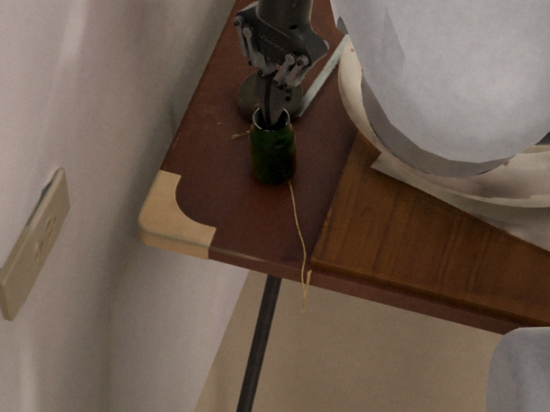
Quick sanity check: the point at (291, 19) more than 0.7 metres out from the camera? (yes/no) Answer: yes
How far does the camera sit from the green jar at pixel (275, 164)? Round it. Answer: 1.3 metres
Would you say the point at (275, 43) is behind the long flat white strip at pixel (317, 81), depth-wise, from the camera's view? (yes/no) Answer: no
Which one is more distant from the lens: the point at (535, 277) or the point at (440, 171)? Answer: the point at (535, 277)
Guess how far the tan string at pixel (309, 272) is from the lens. Round it. Answer: 1.3 metres
From where the camera stands, is the point at (193, 169) or the point at (403, 69) closer? Answer: the point at (403, 69)
If you measured straight from the green jar at pixel (275, 164) to the tan string at pixel (309, 272) with a ruler, what would you get? Round it. Answer: 0.1 metres
how far between the long flat white strip at pixel (317, 81) and the point at (291, 19)
Round it. Answer: 0.3 metres
